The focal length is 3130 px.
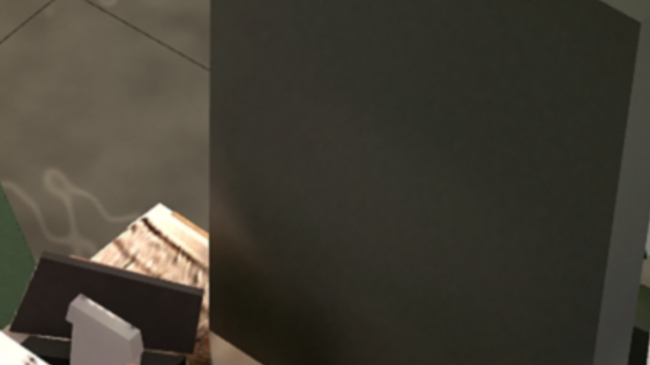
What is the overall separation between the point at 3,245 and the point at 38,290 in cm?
63.9

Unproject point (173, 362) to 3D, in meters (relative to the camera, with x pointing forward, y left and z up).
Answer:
(2.303, 0.112, -0.132)

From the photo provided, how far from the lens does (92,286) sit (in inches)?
91.02

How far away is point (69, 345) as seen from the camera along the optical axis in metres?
2.312

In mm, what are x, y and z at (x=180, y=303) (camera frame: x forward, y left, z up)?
(2294, 106, -88)

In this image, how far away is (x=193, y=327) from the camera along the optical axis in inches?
90.86

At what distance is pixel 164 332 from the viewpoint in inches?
91.38

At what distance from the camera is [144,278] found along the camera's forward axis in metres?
2.294

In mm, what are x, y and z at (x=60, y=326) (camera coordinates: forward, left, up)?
(2334, 197, -107)

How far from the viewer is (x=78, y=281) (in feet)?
7.589

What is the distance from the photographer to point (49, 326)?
2335mm

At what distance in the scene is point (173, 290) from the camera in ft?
7.506

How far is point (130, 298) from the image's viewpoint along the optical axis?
2308 millimetres

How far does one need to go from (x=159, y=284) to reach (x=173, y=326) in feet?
0.133
